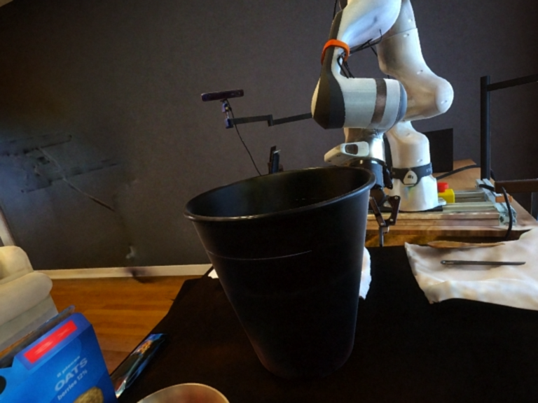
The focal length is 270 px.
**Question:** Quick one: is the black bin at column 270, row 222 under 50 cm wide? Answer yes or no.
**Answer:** Yes

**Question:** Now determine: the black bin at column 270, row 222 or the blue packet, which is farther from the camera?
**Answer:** blue packet

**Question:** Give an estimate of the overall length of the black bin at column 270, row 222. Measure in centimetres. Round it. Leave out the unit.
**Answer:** 32

